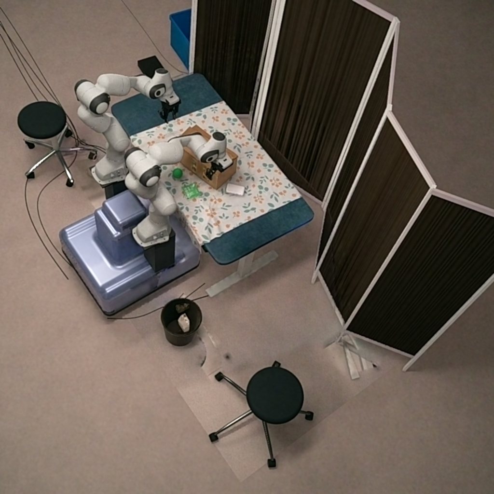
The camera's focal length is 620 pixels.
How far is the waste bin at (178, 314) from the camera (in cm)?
382.6
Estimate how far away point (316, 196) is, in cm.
470.2
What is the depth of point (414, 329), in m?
3.69
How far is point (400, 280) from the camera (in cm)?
333.3
